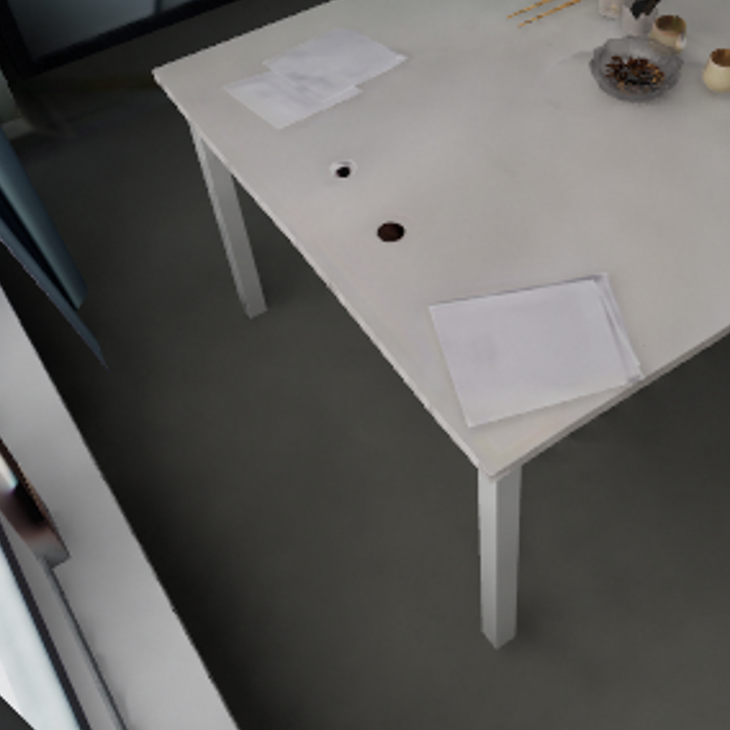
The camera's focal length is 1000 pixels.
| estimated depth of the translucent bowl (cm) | 204 |
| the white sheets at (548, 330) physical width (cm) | 28 |
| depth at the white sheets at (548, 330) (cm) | 160 |
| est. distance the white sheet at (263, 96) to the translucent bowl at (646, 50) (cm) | 78 |
